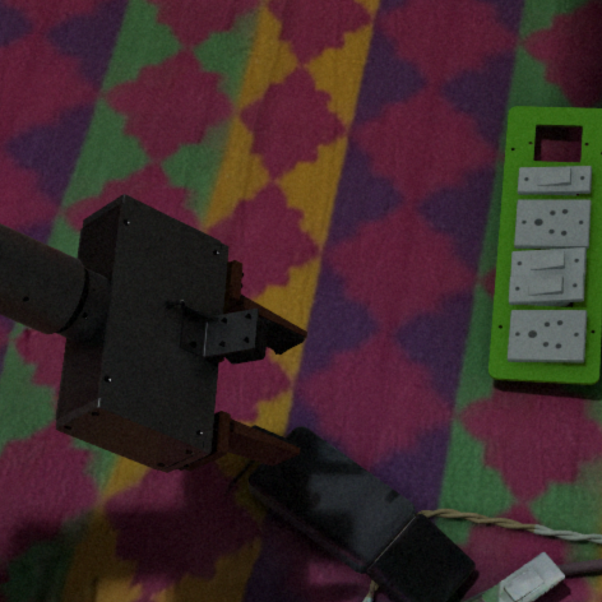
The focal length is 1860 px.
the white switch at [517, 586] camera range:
4 feet
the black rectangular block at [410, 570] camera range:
4 feet
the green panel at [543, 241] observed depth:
5 feet
